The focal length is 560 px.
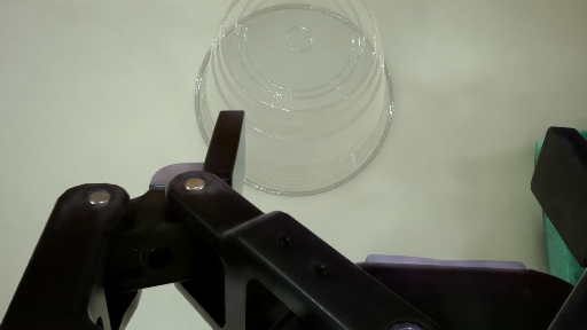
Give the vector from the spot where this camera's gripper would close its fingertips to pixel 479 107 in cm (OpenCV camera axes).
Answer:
(6.1, -1.6, 9.5)

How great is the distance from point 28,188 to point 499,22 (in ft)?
0.787

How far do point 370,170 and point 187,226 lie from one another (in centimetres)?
15.9

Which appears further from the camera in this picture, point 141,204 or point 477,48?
point 477,48

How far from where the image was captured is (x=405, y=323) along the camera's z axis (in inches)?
3.09

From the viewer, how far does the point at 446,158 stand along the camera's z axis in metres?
0.263

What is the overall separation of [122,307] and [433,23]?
21.5 centimetres

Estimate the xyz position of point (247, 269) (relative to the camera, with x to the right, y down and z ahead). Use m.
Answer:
(-0.008, 0.018, 0.096)

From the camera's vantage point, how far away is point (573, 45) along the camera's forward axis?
274mm

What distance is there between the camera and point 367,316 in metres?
0.080

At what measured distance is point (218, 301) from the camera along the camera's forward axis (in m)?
0.118

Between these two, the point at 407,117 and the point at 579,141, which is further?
the point at 407,117

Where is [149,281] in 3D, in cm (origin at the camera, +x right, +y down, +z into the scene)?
(-3.0, 2.5, 11.7)

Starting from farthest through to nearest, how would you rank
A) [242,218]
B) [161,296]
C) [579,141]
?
[161,296]
[579,141]
[242,218]

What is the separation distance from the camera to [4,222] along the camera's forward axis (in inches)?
9.99

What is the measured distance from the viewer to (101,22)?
0.271 m

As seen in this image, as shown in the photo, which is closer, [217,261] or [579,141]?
[217,261]

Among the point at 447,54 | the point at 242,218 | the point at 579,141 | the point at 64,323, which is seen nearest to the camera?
the point at 64,323

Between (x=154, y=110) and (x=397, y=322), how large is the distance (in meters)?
0.207

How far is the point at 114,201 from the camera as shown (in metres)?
0.109

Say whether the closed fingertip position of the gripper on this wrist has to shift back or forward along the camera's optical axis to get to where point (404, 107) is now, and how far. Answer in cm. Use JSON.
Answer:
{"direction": "forward", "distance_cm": 9.4}

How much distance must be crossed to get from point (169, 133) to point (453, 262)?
185mm

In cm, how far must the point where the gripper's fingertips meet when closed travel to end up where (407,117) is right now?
9.7

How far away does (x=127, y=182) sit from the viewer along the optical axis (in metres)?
0.258

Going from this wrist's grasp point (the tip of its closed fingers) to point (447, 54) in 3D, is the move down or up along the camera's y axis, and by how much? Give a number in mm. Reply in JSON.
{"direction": "up", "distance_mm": 42}

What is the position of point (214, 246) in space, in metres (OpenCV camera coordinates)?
(-0.015, 0.015, 0.103)

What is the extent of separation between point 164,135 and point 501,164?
0.525ft
